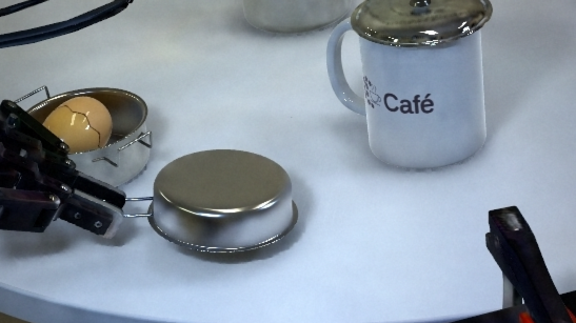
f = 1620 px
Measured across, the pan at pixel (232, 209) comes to 0.114m.
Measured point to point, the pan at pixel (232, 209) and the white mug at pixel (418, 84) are 0.161m apart.
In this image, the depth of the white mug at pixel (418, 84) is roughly 1.074m.
